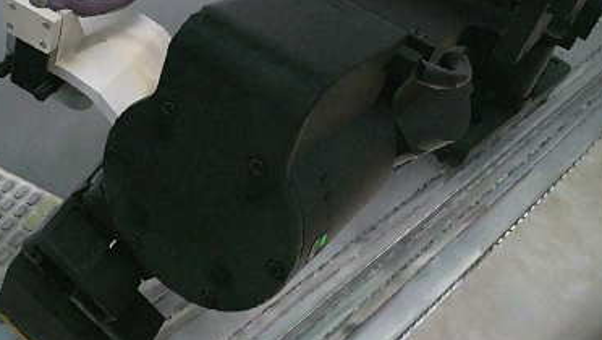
Depth reading at the spot at (505,123)? Around 55.7 centimeters.
What's the depth of the spot at (193,227) in this frame? Around 16.4 centimeters.
How far is the spot at (321,60) from where the picture was taken? Around 14.8 centimeters.
Distance from the spot at (93,83) to the spot at (321,60)? Around 13.1 centimeters.
